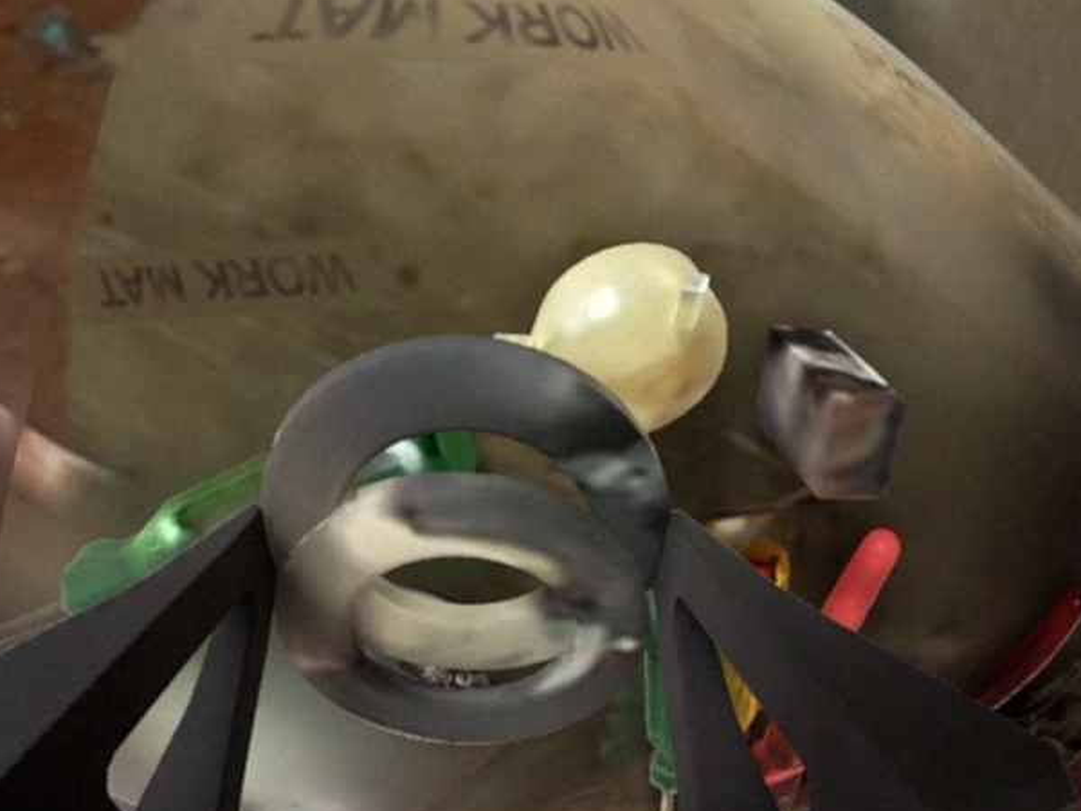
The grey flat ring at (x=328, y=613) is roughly 66 mm across.
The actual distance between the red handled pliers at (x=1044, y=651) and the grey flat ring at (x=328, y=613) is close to 274 mm.
